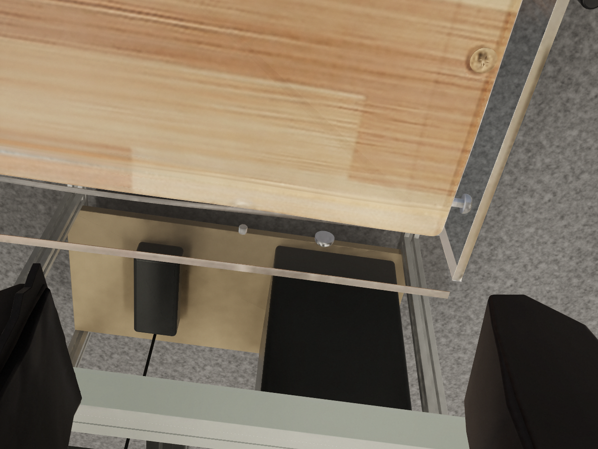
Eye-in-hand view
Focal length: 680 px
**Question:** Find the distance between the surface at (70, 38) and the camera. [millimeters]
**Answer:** 193 millimeters.

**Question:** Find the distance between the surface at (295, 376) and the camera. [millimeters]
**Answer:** 715 millimeters.

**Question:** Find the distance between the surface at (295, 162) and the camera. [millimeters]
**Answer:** 215 millimeters.

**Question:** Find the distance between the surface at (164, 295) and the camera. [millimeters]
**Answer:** 903 millimeters.

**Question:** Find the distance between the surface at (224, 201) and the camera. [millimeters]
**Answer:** 226 millimeters.

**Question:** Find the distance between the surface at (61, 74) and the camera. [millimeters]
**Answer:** 200 millimeters.

